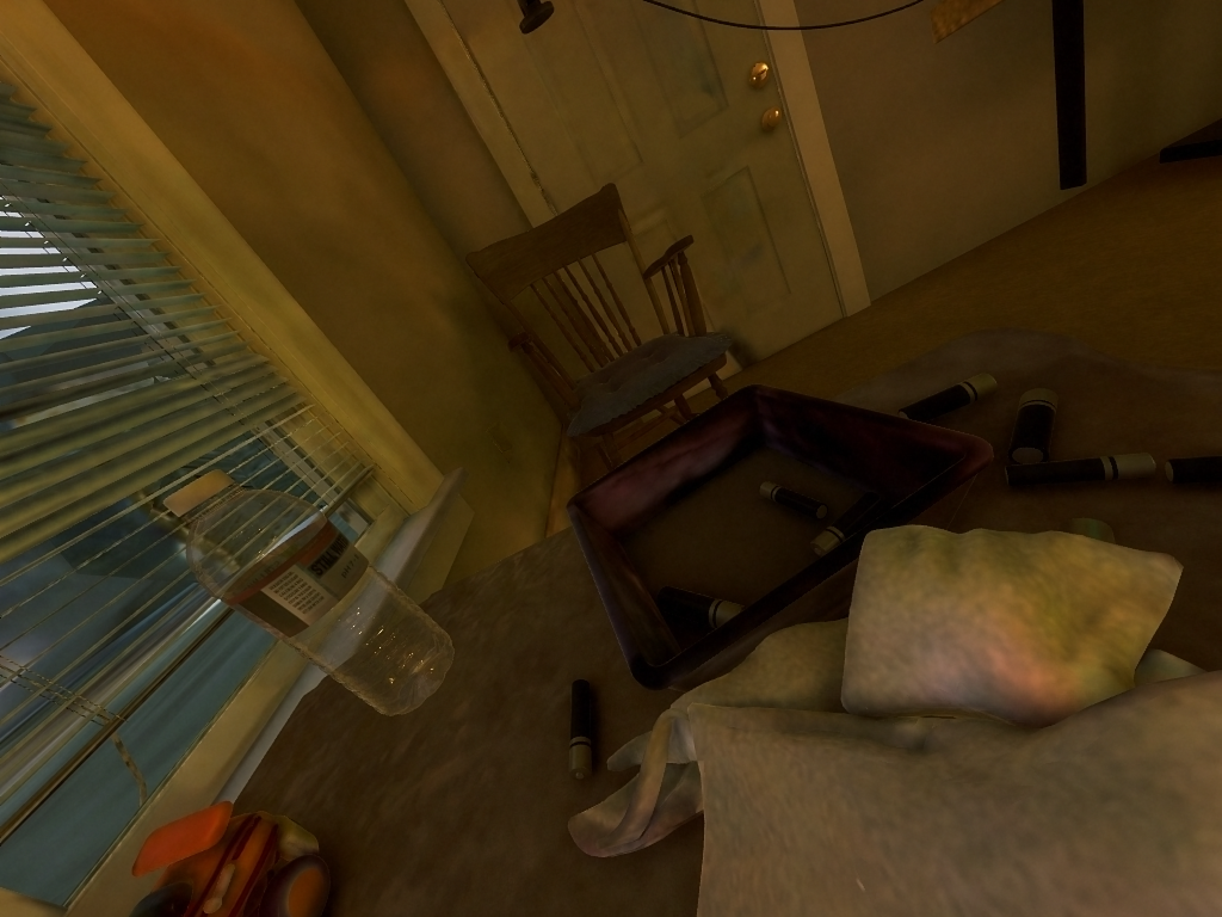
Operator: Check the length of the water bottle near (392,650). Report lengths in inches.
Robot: 6.9 inches
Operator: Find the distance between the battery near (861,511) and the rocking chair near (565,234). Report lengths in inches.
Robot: 52.8 inches
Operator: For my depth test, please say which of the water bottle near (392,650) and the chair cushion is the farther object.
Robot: The chair cushion
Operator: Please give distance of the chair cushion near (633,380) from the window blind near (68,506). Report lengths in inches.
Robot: 38.1 inches
